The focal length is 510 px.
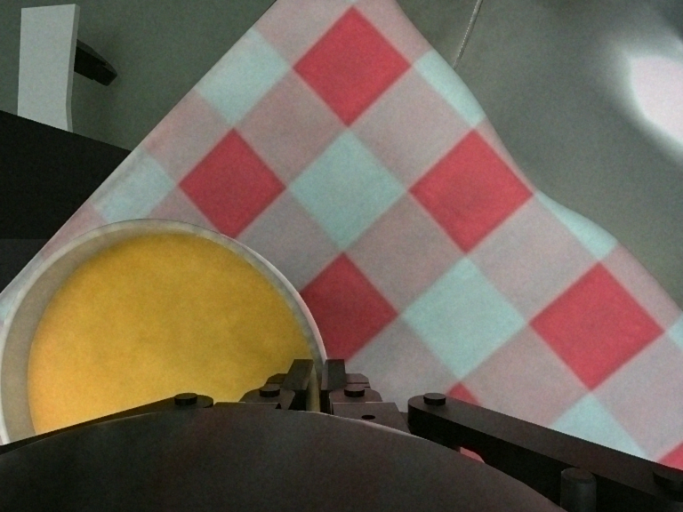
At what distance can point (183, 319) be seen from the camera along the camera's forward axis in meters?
0.17

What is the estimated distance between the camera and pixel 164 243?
0.17 meters

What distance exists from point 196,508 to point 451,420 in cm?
9.0

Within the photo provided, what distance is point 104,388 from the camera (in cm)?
17.7

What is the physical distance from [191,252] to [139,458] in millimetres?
152

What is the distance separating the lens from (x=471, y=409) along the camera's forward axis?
109 millimetres

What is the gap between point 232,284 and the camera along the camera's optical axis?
0.555 feet

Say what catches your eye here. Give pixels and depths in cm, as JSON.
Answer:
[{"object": "white bowl", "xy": [17, 403], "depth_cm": 17.7}]

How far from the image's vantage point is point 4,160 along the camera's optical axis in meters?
0.40

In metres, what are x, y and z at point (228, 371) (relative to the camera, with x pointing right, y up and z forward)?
(-0.038, -0.038, 0.170)

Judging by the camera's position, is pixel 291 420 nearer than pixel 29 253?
Yes

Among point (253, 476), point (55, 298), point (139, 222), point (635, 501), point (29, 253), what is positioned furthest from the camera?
point (29, 253)

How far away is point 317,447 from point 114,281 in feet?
0.55

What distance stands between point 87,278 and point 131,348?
29mm

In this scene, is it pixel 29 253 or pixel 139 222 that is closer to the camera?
pixel 139 222

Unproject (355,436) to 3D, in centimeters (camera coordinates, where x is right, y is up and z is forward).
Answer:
(0.1, -1.0, 3.0)

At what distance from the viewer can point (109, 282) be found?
0.578 feet

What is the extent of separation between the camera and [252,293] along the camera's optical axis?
16.8 centimetres
